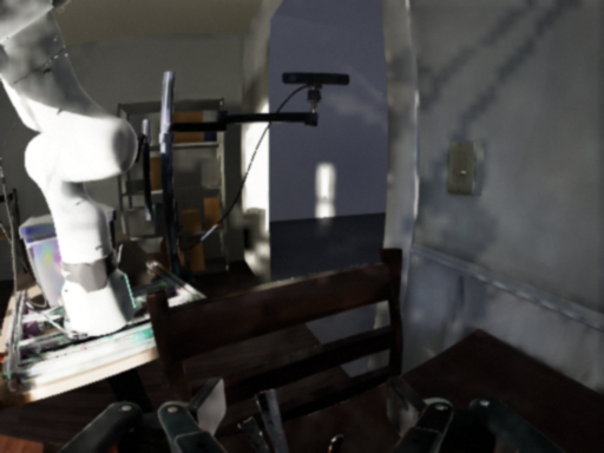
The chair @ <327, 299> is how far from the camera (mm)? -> That's 420 mm.
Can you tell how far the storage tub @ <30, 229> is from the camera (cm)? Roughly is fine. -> About 40 cm from the camera.
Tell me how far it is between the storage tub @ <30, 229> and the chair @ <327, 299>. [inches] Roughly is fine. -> Straight line: 27 in.
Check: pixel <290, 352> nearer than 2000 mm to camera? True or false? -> True
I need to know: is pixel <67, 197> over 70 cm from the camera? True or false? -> False
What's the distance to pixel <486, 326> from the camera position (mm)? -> Looks like 485 mm.
